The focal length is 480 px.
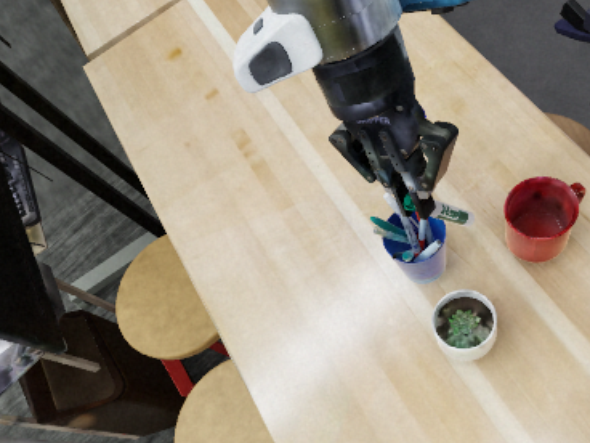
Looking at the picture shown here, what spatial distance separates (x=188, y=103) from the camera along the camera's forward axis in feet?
3.287

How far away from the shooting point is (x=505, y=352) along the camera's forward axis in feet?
1.828

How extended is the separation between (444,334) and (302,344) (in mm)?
209

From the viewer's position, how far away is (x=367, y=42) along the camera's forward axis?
358 millimetres

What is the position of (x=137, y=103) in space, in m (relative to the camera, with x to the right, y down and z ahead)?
(-0.267, -0.197, 1.053)

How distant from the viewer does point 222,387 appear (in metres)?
1.049

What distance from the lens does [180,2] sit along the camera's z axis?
1155mm

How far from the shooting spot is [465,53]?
818 mm

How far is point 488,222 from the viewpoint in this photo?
65.6 centimetres

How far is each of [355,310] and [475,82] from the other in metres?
0.416

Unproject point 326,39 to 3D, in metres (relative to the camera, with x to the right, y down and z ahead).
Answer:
(0.031, -0.116, 0.359)

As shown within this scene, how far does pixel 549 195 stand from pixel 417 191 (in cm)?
25.6

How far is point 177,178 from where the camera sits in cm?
92.1

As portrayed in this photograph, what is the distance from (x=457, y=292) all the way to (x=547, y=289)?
0.128m
